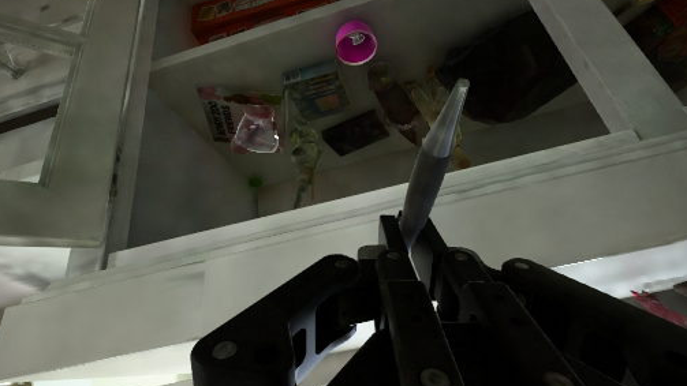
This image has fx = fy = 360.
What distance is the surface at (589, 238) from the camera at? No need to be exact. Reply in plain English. 10 in, roughly.
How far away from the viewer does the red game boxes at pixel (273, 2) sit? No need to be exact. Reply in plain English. Its depth is about 27 in.
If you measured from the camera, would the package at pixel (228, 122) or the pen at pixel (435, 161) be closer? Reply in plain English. Pretty sure it's the pen.
